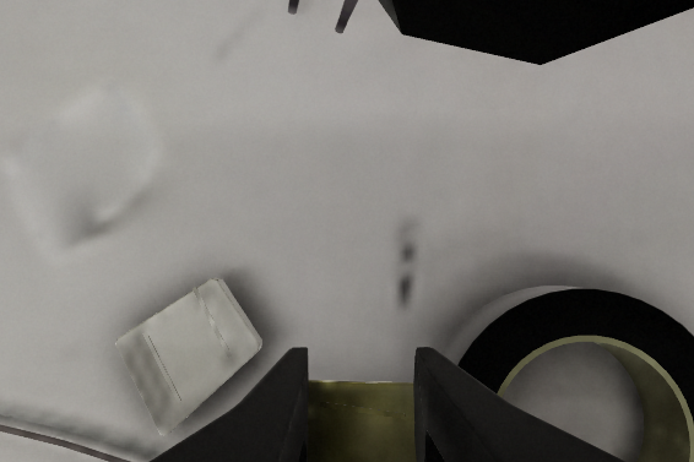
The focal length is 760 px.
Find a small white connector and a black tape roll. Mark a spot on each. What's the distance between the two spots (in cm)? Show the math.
Small white connector: at (169, 387), depth ~ 15.6 cm
Black tape roll: at (679, 443), depth ~ 14.7 cm
Offset across the image ~ 10.1 cm
Depth offset = 15.6 - 14.7 = 0.9 cm
Total distance = sqrt(offset across the image**2 + depth offset**2) = sqrt(10.1**2 + 0.9**2) = 10.1 cm
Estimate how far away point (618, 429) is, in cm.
16.4
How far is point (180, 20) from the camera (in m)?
0.18
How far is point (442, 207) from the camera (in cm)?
17.1
